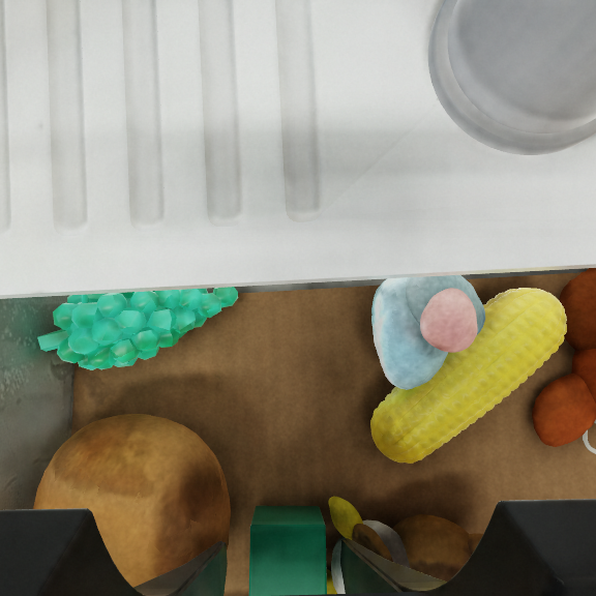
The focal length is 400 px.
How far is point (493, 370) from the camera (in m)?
0.150
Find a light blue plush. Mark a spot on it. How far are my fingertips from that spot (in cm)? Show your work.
Where the fingertips would meet: at (284, 550), depth ≈ 14.3 cm
Light blue plush: at (420, 322), depth ≈ 14.0 cm
Forward = object depth - fingertip depth = 14.0 - 14.3 = -0.3 cm
Right of the fingertips ≈ 4.8 cm
Down from the fingertips ≈ -8.3 cm
Distance = √(forward² + right² + down²) = √((-0.3)² + 4.8² + (-8.3)²) = 9.6 cm
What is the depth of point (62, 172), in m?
0.095
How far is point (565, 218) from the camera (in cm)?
9.0
